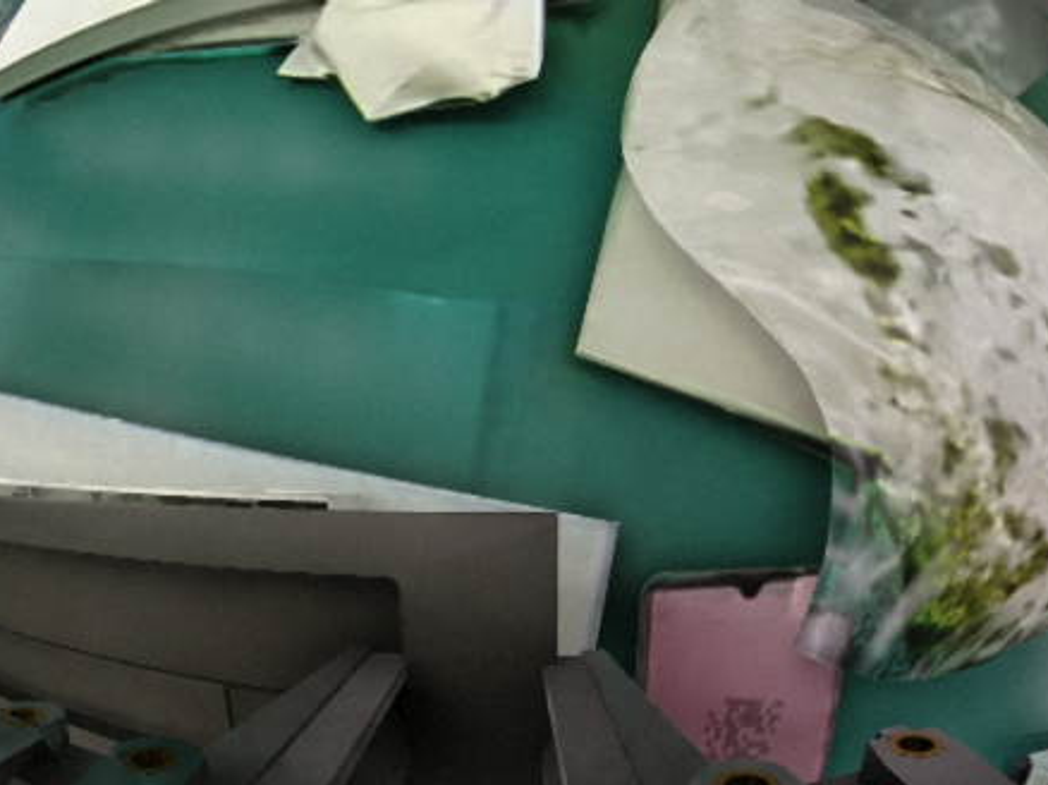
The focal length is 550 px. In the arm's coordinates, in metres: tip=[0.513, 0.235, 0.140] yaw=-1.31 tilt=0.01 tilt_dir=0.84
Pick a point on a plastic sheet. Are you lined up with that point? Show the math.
Plastic sheet: at (752, 140)
Where the gripper would land: (486, 650)
Gap right in the picture ≈ 0.081 m
Gap up in the picture ≈ 0.148 m
Picture right, in the arm's axes = (cos(yaw), sin(yaw)) = (cos(-1.31), sin(-1.31)) = (0.258, -0.966)
Picture up, in the arm's axes = (-sin(yaw), cos(yaw)) = (0.966, 0.258)
Move = gap right × picture right + gap up × picture up = 0.081 × (0.258, -0.966) + 0.148 × (0.966, 0.258) = (0.164, -0.040) m
Target = tip + move = (0.513, 0.235) + (0.164, -0.040) = (0.677, 0.195) m
Length of the move = √(0.164² + (-0.040)²) = 0.169 m
Lined up (within 0.02 m)? 0.169 ≥ 0.02, so no
